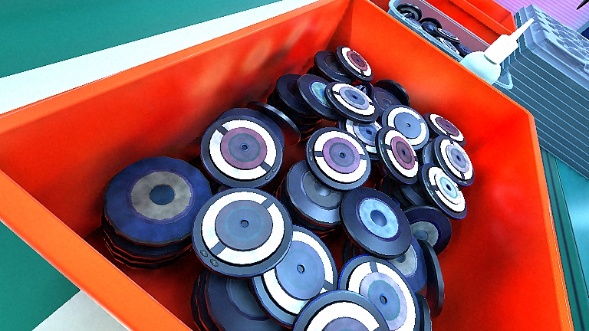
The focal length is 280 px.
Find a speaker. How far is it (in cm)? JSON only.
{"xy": [351, 66], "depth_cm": 27.7}
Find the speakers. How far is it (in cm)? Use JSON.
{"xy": [141, 232], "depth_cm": 12.8}
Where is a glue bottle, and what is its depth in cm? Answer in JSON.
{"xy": [490, 57], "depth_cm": 36.0}
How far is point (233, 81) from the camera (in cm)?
18.1
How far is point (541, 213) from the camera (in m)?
0.17
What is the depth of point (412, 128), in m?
0.26
